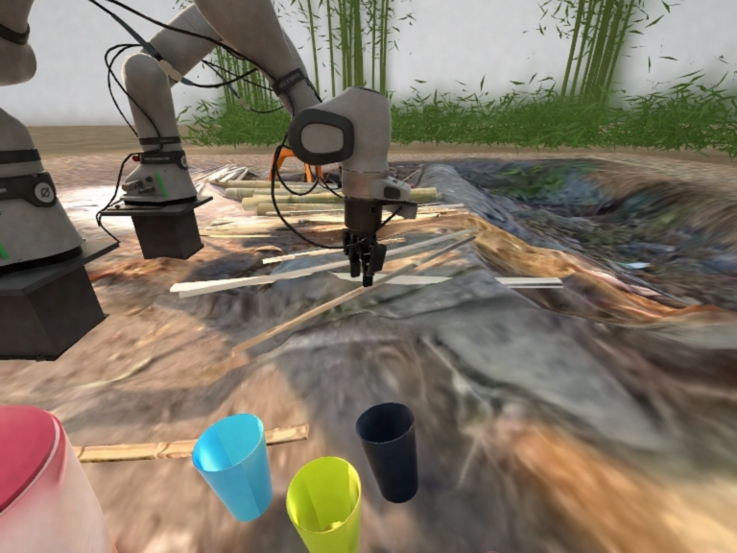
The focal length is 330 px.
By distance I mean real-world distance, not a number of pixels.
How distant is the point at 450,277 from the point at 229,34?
0.60m

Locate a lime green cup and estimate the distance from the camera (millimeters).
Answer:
(324, 492), 357 millimeters

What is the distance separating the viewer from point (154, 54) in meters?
0.58

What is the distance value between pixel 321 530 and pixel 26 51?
2.856 feet

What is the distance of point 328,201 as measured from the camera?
170.8 cm

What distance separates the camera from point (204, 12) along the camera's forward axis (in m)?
0.48

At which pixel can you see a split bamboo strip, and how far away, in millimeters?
[88, 455], 445 millimeters

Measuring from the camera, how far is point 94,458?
1.451ft

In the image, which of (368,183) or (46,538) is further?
(368,183)

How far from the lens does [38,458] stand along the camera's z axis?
0.763 feet

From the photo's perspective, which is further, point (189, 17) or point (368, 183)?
point (189, 17)

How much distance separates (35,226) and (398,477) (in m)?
0.73

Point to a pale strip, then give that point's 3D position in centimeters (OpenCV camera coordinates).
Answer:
[541, 281], at (35.8, 1.1, 68.3)

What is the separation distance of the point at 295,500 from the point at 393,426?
5.95 inches

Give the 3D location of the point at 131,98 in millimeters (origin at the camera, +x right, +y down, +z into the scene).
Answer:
(-637, -479, 889)

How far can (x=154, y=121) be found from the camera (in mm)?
948

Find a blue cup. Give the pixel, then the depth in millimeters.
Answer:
(226, 471), 331 millimeters

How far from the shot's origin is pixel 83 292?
2.354 ft

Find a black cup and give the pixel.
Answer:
[392,471]

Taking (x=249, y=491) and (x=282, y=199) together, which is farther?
(x=282, y=199)

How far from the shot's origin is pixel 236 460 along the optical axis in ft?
1.34

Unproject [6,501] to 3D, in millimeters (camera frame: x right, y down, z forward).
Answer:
(-228, 142, 208)
